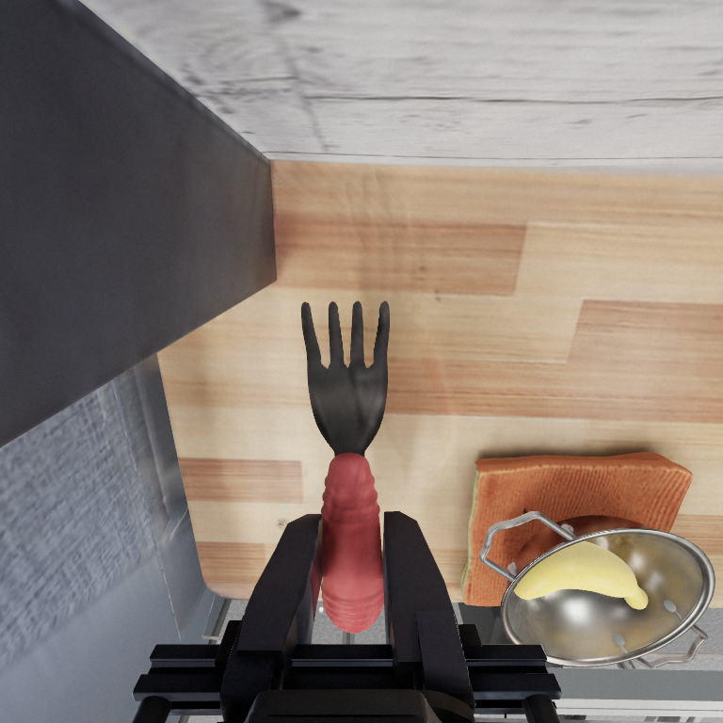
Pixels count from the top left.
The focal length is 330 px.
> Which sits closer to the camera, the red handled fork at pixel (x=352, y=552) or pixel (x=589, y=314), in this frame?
That would be the red handled fork at pixel (x=352, y=552).
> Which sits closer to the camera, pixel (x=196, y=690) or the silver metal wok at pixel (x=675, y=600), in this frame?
That would be pixel (x=196, y=690).
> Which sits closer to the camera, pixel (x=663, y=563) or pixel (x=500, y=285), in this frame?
That would be pixel (x=500, y=285).
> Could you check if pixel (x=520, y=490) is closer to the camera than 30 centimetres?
Yes
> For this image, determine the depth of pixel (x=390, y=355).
15.6 centimetres from the camera.
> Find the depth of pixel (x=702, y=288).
Roughly 14.4 centimetres.
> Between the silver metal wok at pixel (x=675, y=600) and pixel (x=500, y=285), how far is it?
My estimate is 18.4 centimetres.
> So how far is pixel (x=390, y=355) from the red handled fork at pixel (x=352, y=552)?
Around 8.2 centimetres, point to point.
